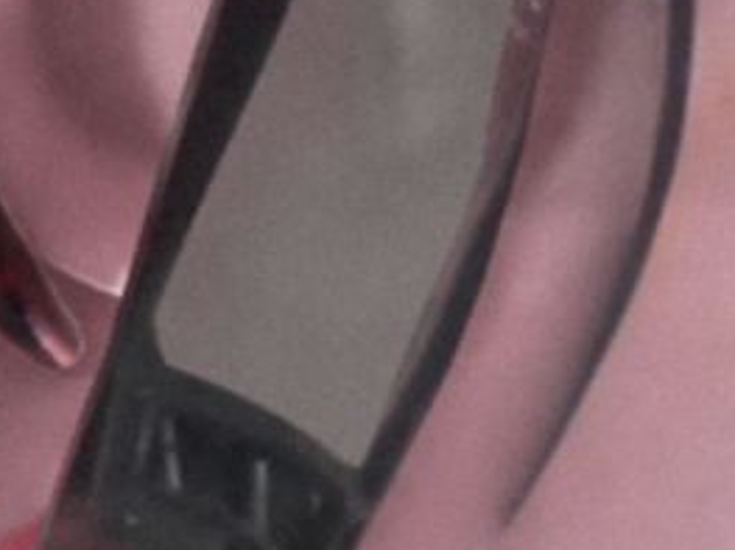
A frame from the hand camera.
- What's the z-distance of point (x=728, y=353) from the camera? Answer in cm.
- 26.9 centimetres
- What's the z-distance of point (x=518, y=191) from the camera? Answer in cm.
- 32.4 centimetres
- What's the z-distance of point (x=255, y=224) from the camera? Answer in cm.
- 21.5 centimetres
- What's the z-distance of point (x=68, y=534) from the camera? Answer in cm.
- 22.5 centimetres
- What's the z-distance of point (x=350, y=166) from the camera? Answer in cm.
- 21.9 centimetres
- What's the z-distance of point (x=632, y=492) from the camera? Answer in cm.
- 28.2 centimetres
